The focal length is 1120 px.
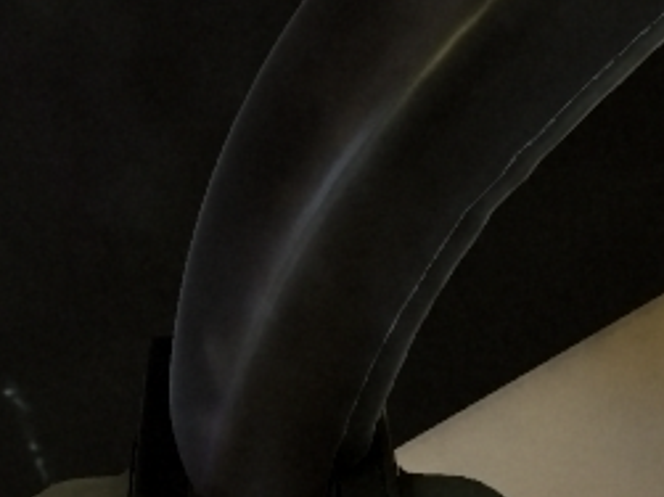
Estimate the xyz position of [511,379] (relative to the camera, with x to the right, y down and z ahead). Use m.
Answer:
(0.042, 0.031, 0.272)

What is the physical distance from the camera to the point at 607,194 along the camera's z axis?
25.2 cm

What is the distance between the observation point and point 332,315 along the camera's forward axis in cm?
10.5

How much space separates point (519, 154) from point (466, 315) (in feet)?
0.529

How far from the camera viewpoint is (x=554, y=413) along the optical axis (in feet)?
0.924

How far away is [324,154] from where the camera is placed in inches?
3.96

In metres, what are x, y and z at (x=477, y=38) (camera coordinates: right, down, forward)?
(0.012, -0.017, 0.093)

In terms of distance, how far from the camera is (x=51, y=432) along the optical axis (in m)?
0.265

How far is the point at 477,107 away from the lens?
0.315ft

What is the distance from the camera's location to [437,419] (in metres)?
0.275

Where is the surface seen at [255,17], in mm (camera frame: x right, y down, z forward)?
(-16, -46, 225)

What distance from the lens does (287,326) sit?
0.105 m

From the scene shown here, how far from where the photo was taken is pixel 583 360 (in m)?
0.275
